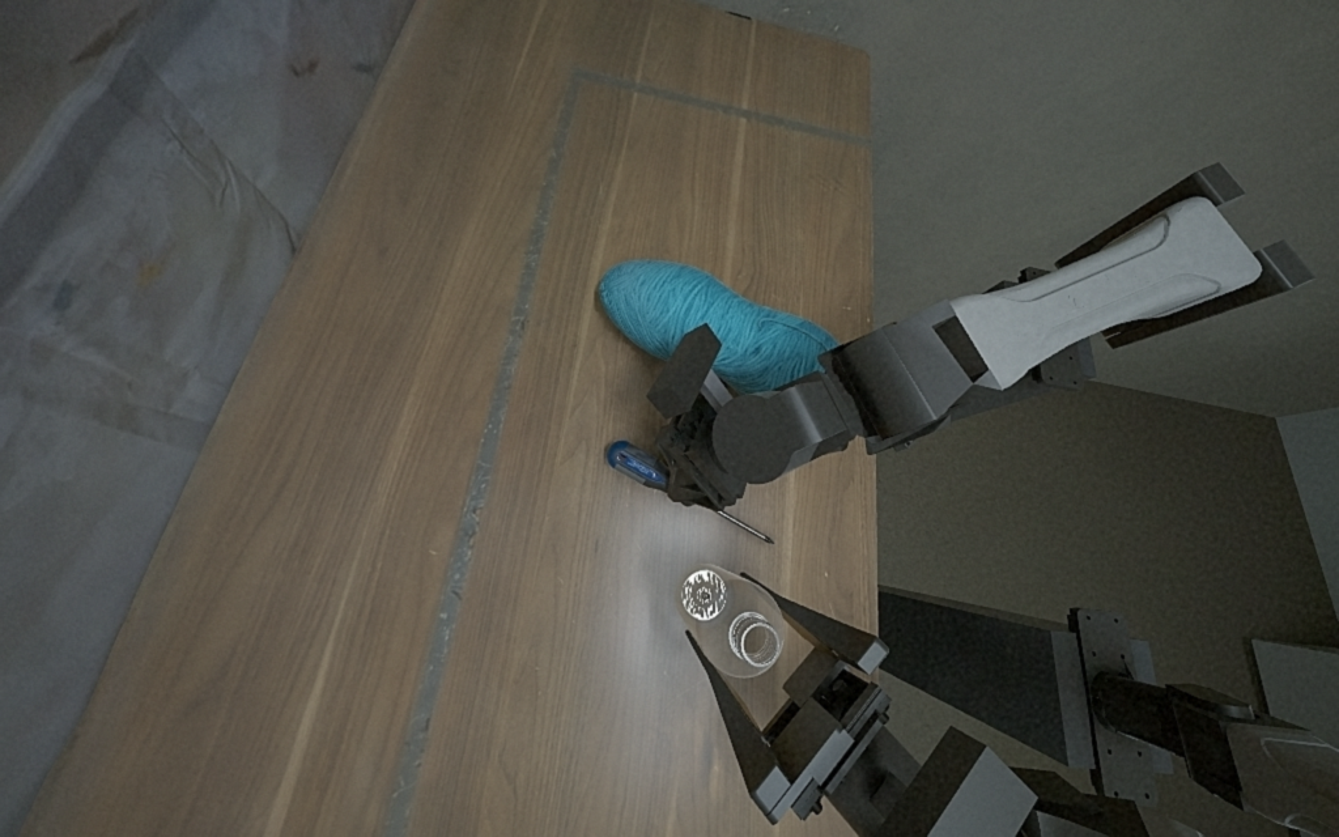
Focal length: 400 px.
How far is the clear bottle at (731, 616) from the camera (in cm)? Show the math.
Actual span ≈ 6.2 cm
Edge pixels: (695, 639), (769, 593)
Apparent span = √((769 - 695)² + (639 - 593)²) = 87 px
Depth = focal length × actual span / apparent span = 400 × 6.2 / 87 = 28.5 cm
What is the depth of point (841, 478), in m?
0.501
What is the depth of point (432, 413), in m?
0.450
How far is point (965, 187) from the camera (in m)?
0.950
